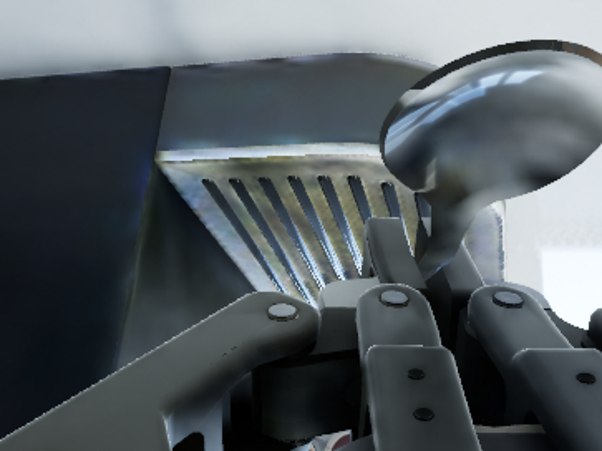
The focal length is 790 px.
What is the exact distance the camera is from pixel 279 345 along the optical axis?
4.69 inches

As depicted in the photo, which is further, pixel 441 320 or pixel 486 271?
pixel 486 271

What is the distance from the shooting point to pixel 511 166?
131 millimetres

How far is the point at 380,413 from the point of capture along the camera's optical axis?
9.5 centimetres

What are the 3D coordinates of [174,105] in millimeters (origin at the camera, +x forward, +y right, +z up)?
(281, -45, 43)

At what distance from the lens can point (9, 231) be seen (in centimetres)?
27.3

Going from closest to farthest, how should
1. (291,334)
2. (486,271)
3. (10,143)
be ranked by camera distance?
(291,334) < (10,143) < (486,271)

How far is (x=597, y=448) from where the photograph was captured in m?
0.091

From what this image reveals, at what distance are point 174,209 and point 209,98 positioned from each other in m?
0.043

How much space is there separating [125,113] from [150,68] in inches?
0.79

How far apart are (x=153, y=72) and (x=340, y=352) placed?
18.9cm

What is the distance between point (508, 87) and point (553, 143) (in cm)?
1.4

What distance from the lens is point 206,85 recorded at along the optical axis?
0.924ft

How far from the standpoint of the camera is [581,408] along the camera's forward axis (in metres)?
0.098

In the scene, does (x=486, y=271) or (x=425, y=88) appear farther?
(x=486, y=271)

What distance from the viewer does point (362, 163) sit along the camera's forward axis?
261 mm

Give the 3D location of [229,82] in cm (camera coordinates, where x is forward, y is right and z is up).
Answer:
(28.0, -2.5, 5.1)
